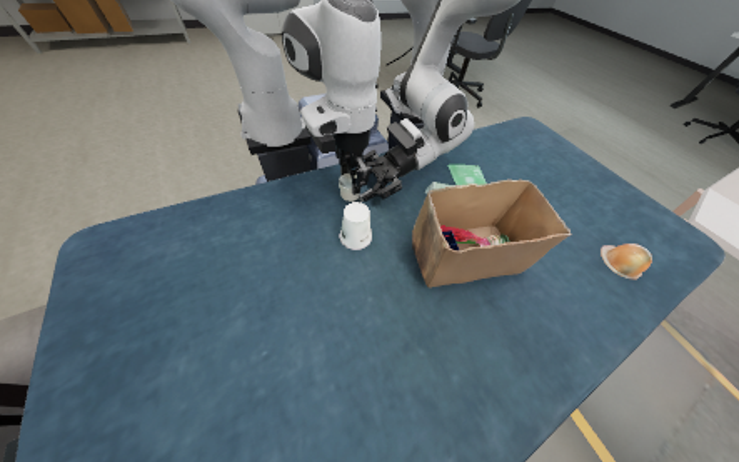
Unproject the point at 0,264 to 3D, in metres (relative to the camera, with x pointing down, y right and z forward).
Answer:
(0.152, -1.708, 1.287)

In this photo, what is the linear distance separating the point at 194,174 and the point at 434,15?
1752 mm

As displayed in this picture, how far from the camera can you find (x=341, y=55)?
352 millimetres

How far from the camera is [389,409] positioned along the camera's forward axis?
1.295 ft

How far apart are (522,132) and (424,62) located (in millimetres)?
568

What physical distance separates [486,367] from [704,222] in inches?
60.96

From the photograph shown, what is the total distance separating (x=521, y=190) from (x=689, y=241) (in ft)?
1.869

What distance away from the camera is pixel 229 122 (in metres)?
2.044

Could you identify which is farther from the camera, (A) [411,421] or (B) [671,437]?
(B) [671,437]

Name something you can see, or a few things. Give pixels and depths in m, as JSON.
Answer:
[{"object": "cardboard box", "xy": [479, 202], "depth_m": 0.513}, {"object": "white cup", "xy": [354, 222], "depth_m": 0.495}]

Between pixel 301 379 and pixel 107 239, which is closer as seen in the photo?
pixel 301 379

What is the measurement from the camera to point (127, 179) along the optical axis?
1.637 metres

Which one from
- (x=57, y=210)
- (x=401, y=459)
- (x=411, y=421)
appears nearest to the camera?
(x=401, y=459)

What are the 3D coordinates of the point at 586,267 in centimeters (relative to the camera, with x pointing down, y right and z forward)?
(8.6, 51.4, 56.1)

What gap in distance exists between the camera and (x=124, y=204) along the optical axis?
1.526m

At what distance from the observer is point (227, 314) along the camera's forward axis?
0.467m

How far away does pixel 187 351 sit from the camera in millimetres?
432

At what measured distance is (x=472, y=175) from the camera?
709 millimetres
